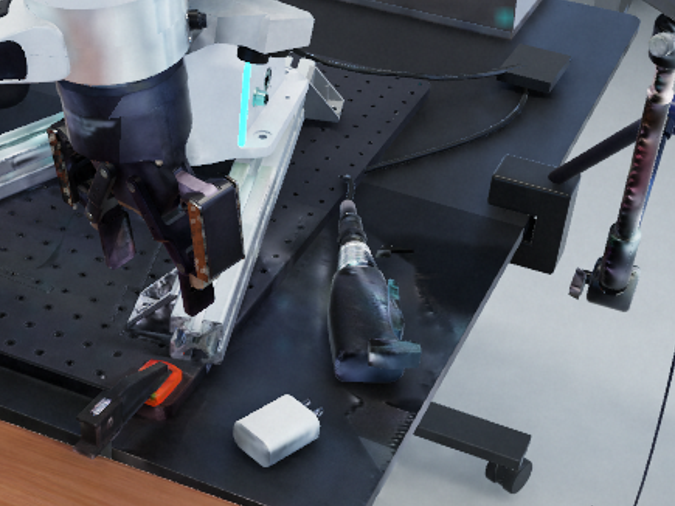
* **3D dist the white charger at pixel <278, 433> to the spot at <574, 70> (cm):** 74.9
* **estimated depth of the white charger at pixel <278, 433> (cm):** 83.5
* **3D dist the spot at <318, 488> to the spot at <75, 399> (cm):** 19.3
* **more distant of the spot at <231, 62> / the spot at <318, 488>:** spot at <231, 62>
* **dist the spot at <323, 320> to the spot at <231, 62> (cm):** 23.2
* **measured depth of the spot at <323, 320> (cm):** 98.6
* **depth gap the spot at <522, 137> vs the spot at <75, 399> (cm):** 39.9
